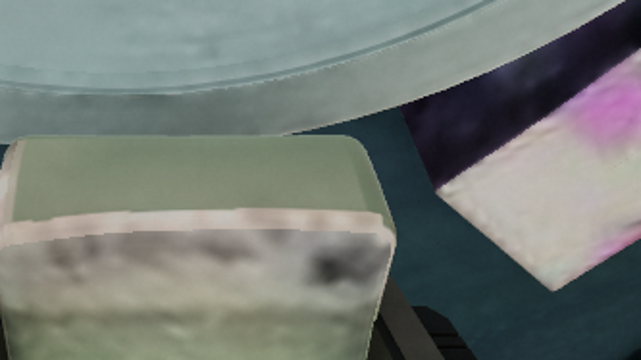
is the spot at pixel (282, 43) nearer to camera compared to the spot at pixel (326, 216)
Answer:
no
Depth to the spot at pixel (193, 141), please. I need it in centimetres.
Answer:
approx. 13.5 centimeters
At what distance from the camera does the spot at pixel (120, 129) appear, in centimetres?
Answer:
approx. 16.6 centimeters
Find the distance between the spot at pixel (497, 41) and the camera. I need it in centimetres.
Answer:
approx. 16.7 centimeters
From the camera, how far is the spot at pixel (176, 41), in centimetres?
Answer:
approx. 16.9 centimeters
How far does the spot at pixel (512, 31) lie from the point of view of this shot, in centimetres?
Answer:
approx. 16.6 centimeters
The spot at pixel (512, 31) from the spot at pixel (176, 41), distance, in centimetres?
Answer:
approx. 5.8 centimeters
